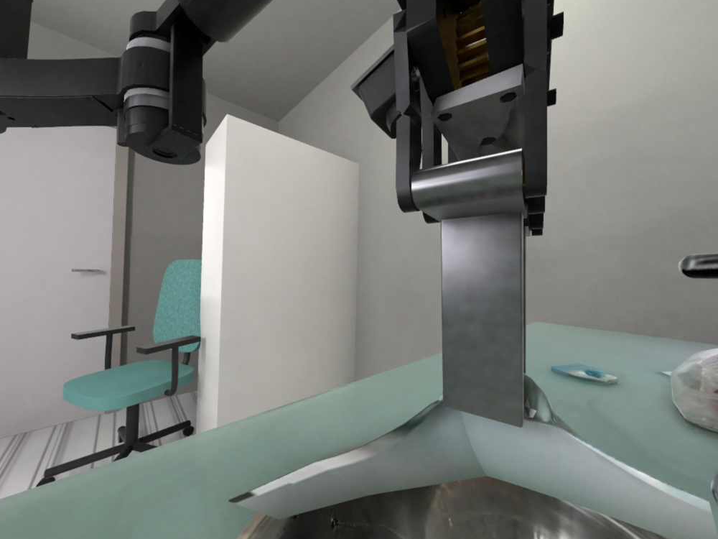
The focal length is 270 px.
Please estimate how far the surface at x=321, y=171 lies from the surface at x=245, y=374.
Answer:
It comes to 1.21 m.
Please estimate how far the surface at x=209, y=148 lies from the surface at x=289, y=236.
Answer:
It comes to 0.69 m.
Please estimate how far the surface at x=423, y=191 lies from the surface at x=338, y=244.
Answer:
It comes to 1.67 m.
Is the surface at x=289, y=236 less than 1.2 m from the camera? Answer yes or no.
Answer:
No
